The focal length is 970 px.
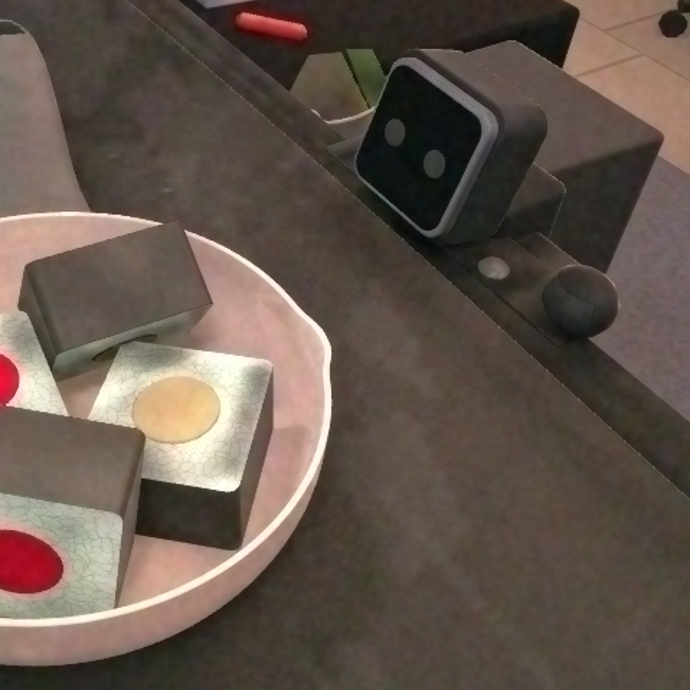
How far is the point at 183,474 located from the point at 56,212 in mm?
86

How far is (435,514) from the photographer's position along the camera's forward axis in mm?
232

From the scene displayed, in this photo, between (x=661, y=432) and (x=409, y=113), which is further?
(x=409, y=113)

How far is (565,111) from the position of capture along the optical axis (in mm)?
881

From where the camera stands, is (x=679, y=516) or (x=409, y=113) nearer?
(x=679, y=516)

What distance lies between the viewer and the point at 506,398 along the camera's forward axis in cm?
26.1

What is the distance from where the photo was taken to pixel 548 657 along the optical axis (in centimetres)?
21.1

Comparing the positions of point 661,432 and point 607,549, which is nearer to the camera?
point 607,549

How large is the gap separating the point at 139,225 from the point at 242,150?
0.298 feet

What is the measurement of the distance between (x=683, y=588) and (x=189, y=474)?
0.12m

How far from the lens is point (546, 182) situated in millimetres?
315

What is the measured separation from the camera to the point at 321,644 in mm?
205

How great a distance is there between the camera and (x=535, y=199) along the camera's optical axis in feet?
1.01

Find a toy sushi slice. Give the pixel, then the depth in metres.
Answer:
(29, 552), 0.176 metres

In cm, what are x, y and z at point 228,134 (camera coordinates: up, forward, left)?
(7.3, 33.1, 4.0)

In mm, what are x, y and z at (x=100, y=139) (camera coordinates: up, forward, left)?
(70, 319, 83)

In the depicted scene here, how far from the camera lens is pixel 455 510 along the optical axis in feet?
0.77

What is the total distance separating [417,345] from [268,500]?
0.07 metres
